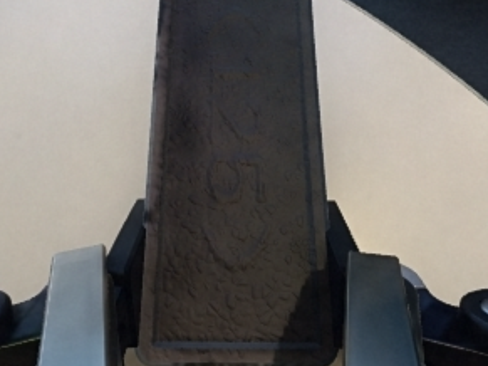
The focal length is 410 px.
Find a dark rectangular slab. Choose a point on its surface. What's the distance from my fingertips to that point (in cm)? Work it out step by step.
Where the fingertips would meet: at (236, 225), depth ≈ 13.1 cm
Dark rectangular slab: at (267, 284), depth ≈ 10.4 cm
Forward = object depth - fingertip depth = 10.4 - 13.1 = -2.7 cm
Right of the fingertips ≈ 0.8 cm
Down from the fingertips ≈ 1.0 cm
Straight-line distance = sqrt(forward^2 + right^2 + down^2) = sqrt((-2.7)^2 + 0.8^2 + 1.0^2) = 3.0 cm
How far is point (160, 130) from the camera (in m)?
0.12
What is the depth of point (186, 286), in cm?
10.4
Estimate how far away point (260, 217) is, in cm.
11.0
